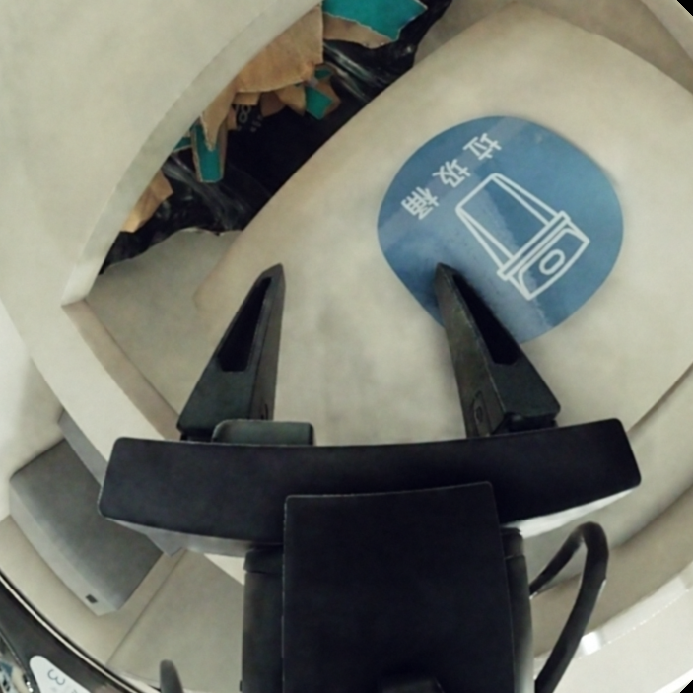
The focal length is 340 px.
Input: Give me the range from the camera to the surface at x=510, y=171. Measure in centimetres.
Output: 11.6 cm
Input: Is the gap between the camera and the surface at x=581, y=310 smaller than 5 cm?
Output: No
Input: Which has the lower depth value, the surface at x=324, y=173 or the surface at x=185, y=352?
Output: The surface at x=324, y=173
Input: Estimate depth: the surface at x=519, y=372. Measure in centimetres.
Output: 7.8 cm
Input: What's the range from the camera to the surface at x=108, y=325? Measure in centimetres.
Output: 18.2 cm
Input: dist the surface at x=510, y=171 to the surface at x=581, y=310? Measure in centimetres.
Output: 6.4 cm
